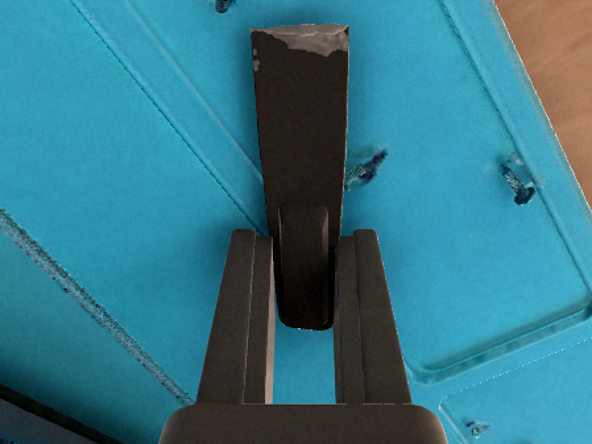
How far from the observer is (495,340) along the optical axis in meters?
0.17

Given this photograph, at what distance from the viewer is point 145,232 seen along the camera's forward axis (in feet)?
0.50

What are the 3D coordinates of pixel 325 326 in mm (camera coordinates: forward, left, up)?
(155, -5, -20)

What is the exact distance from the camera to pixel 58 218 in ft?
0.49

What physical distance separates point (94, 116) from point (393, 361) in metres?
0.06

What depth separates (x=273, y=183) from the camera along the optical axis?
138 millimetres

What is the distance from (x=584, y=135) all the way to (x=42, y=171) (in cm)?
9.6

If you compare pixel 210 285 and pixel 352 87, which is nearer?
pixel 352 87

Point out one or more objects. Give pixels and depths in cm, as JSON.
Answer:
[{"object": "screw", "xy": [521, 193], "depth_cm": 14.6}, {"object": "black tapered bar", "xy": [310, 181], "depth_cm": 13.6}]

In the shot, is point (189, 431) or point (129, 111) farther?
point (129, 111)

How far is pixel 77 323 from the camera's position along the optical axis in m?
0.17

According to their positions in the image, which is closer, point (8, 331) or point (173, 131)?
point (173, 131)

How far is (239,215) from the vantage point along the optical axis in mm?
151

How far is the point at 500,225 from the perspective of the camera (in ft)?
0.51

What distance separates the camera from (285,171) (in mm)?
136

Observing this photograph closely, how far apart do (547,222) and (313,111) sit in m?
0.05

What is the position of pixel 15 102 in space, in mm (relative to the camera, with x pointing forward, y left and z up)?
(135, 46, 20)
